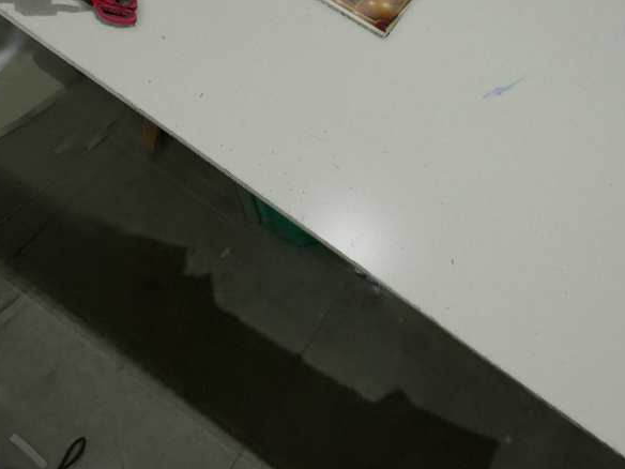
Q: Of the red handled scissors at pixel 105,1 and the spot at pixel 35,449, which lies nearer to the camera?
A: red handled scissors at pixel 105,1
Q: If I drew a straight line from the red handled scissors at pixel 105,1 to the spot at pixel 476,387, how long would it be? I need it in m. Digits only.
A: 1.5
Q: Is the spot at pixel 32,390 out past 0.64 m from the camera? Return a boolean.
A: True
Q: Checking: how far is the spot at pixel 325,205 from my camera right now? I need it in m. Digits only.
A: 0.8
Q: Compute the norm of the vector from the spot at pixel 28,462 to the spot at pixel 278,254. I need it in m. Digits only.
A: 0.9
Q: Say how much deeper the spot at pixel 476,387 sits than the spot at pixel 28,462. I need it in m. Digits only.
A: 0.3
Q: At what distance from the camera does the spot at pixel 278,254 appear? I need it in m. Digits only.
A: 1.7
